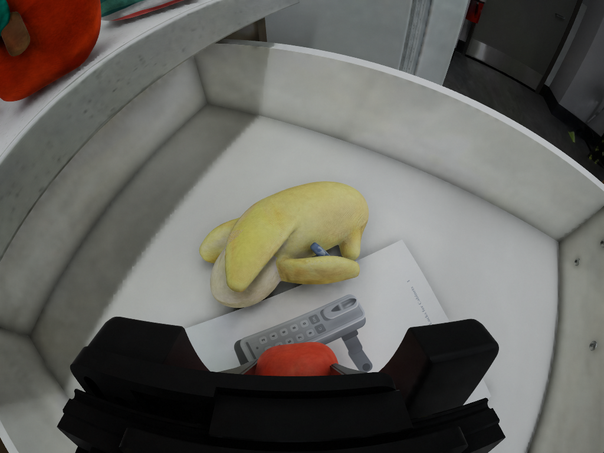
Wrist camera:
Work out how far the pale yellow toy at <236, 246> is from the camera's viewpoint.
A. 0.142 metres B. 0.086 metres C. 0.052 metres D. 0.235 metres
A.
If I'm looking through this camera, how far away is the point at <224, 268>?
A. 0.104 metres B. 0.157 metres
B.
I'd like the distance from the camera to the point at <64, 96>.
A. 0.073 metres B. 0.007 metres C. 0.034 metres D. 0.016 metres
A.
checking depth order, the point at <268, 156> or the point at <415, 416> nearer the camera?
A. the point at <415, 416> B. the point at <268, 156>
A.
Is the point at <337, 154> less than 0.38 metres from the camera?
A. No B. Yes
B.
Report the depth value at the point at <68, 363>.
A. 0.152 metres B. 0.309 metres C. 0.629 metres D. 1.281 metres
A.
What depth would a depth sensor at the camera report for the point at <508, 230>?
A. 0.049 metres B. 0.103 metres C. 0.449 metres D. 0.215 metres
D.
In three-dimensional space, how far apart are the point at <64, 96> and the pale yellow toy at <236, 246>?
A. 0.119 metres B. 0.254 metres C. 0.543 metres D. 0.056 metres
A.
